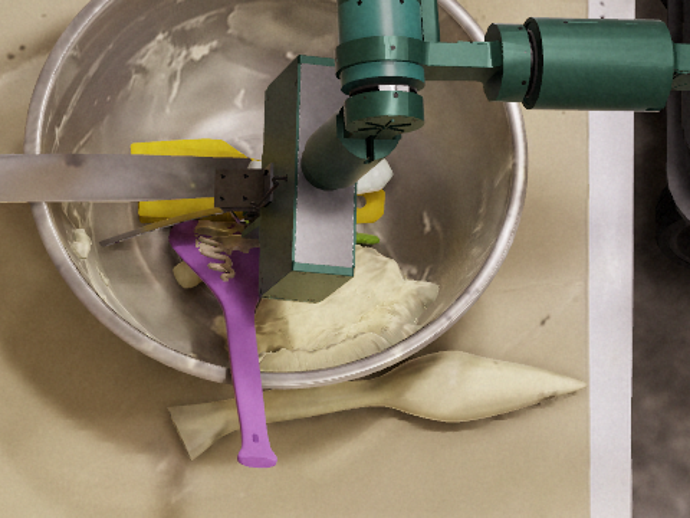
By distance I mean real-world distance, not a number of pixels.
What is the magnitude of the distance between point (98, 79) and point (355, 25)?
348 mm

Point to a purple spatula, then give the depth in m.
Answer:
[230, 266], 2.489 m

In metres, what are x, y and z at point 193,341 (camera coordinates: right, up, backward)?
(-0.108, -0.059, -2.504)

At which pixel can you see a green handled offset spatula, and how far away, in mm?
[180, 219], 2519 mm

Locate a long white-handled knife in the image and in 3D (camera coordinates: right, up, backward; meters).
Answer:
[125, 174], at (-0.153, 0.059, -2.461)

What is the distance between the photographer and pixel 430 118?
2.56m

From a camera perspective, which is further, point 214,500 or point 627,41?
point 214,500

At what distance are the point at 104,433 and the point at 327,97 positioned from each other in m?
0.31

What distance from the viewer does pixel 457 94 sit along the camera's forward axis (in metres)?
2.53

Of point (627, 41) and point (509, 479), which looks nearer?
point (627, 41)

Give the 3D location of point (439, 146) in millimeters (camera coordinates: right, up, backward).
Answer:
(68, 82, -2554)

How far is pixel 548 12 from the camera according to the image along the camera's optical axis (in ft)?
8.68

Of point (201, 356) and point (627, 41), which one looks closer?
point (627, 41)

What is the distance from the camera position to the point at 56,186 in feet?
7.97

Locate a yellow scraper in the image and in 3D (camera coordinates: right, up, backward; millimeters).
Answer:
(193, 143), at (-110, 84, -2563)

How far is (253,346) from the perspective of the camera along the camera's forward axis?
2.39 m

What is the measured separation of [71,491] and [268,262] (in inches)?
8.87

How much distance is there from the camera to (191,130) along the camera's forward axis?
101.67 inches

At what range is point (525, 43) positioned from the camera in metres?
2.24

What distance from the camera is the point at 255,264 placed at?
8.202ft

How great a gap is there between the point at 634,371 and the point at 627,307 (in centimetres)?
86.4
